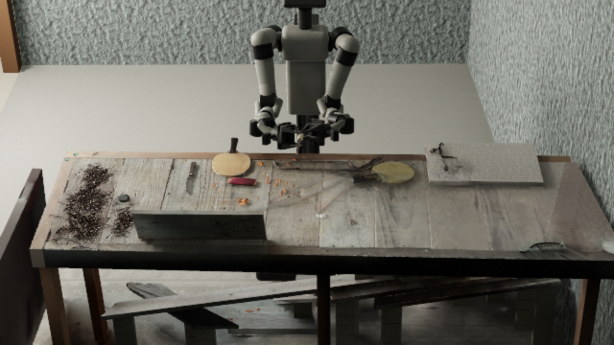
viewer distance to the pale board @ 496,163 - 4.73 meters
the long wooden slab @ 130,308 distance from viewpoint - 4.96 meters
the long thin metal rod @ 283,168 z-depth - 4.75 meters
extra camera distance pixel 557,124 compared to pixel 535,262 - 0.94 meters
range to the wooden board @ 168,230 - 4.32 meters
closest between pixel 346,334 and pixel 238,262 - pixel 238,262
